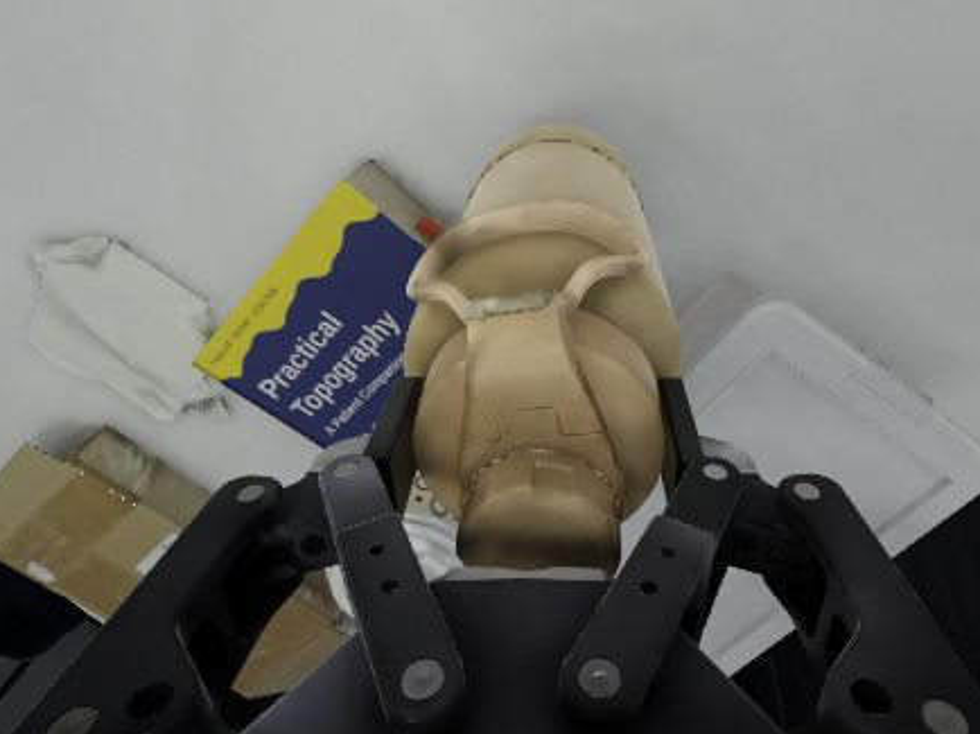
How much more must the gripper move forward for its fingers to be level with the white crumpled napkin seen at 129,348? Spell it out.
twenty-five centimetres
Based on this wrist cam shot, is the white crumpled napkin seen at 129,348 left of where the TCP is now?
yep
